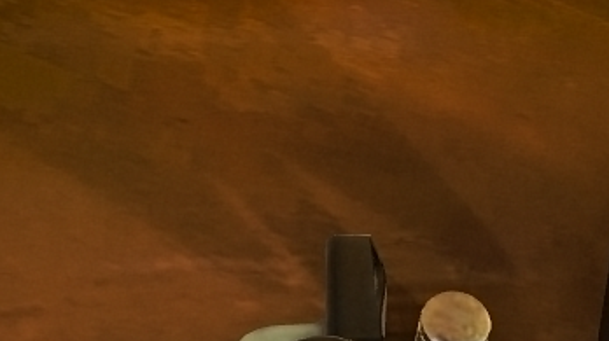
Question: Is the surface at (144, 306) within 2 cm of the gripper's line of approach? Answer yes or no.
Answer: no

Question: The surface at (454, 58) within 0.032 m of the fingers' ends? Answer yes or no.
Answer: no

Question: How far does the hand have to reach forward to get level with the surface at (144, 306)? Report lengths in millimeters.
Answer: 8 mm

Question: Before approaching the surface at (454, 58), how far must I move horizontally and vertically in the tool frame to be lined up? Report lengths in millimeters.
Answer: right by 2 mm, up by 23 mm

